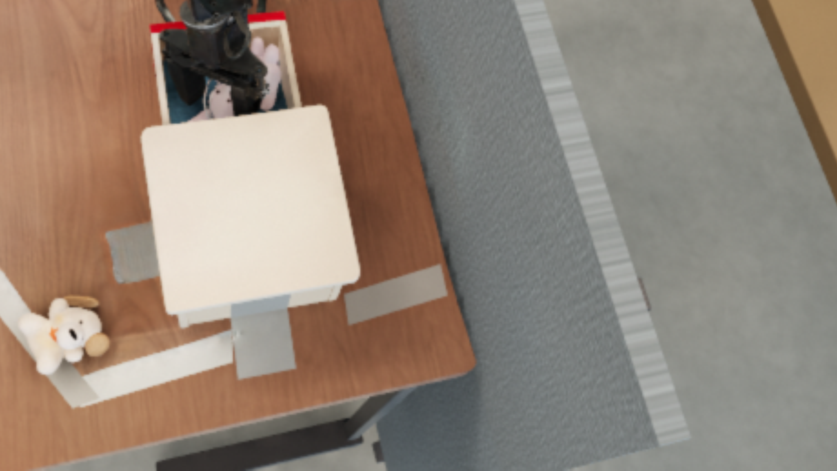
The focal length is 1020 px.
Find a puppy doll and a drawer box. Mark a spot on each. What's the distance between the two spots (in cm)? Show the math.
Puppy doll: pixel (39, 333), depth ≈ 81.6 cm
Drawer box: pixel (277, 177), depth ≈ 80.8 cm
Gap across the image ≈ 22.9 cm
Depth gap = 81.6 − 80.8 = 0.8 cm
Straight-line distance = √(gap across the image² + depth gap²) = √(22.9² + 0.8²) = 22.9 cm
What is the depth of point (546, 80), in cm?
64.4
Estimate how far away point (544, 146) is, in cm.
65.4
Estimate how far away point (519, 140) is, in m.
0.697
